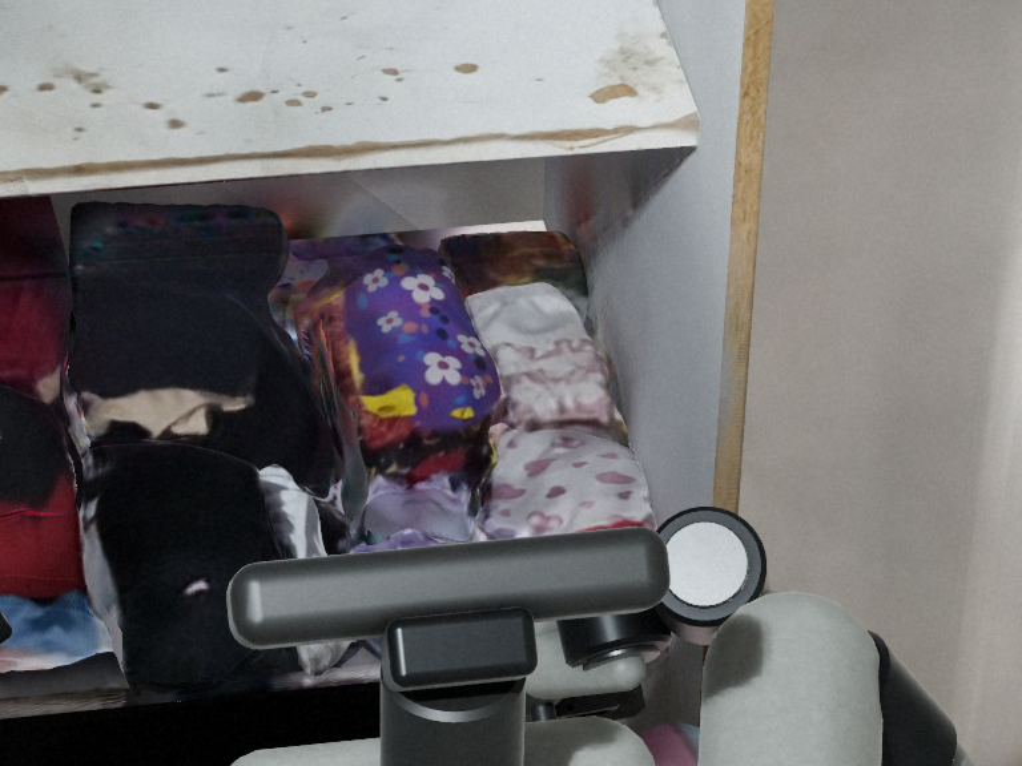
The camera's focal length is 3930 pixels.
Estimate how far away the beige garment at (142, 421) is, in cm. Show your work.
Actual size: about 9.4 cm
Edges: (77, 412), (220, 433)
Apparent size = sqrt((220 - 77)^2 + (433 - 412)^2) = 145 px
Depth = focal length * actual size / apparent size = 3930 * 9.4 / 145 = 254.8 cm
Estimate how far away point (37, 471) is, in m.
2.409
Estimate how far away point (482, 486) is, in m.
2.507
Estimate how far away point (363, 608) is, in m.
1.576
